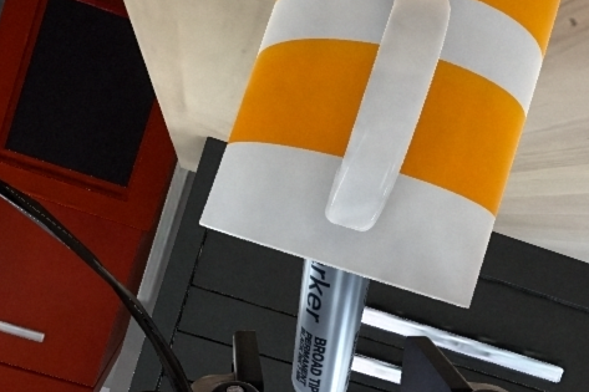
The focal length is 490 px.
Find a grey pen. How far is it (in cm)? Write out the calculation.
Location: (329, 299)
Opposite edges: (296, 329), (357, 341)
Span in the image = √((357 − 296)² + (341 − 329)²) = 62 px
Physical span ≈ 2.0 cm
Depth = focal length × physical span / span in the image = 490 × 2.0 / 62 = 15.8 cm
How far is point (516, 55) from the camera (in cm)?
10.1
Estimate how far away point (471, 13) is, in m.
0.096
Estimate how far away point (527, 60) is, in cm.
10.4
